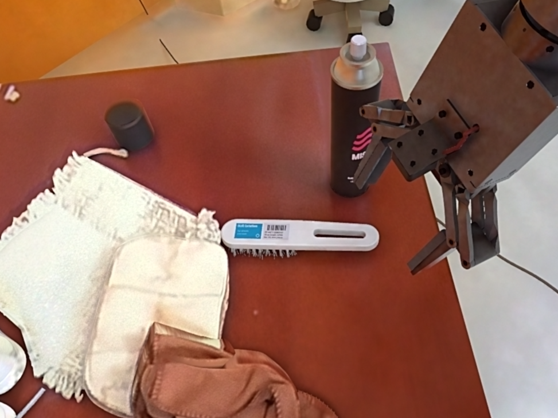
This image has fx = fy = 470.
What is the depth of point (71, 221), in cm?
56.6
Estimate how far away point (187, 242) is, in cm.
53.7
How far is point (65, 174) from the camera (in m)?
0.605
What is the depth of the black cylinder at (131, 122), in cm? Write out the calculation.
Physical span ≈ 5.1 cm
Endpoints: (111, 133), (147, 115)
Apparent span = √((147 − 111)² + (133 − 115)²) = 40 px
Distance = focal length × physical span / apparent span = 470 × 5.1 / 40 = 59.9 cm
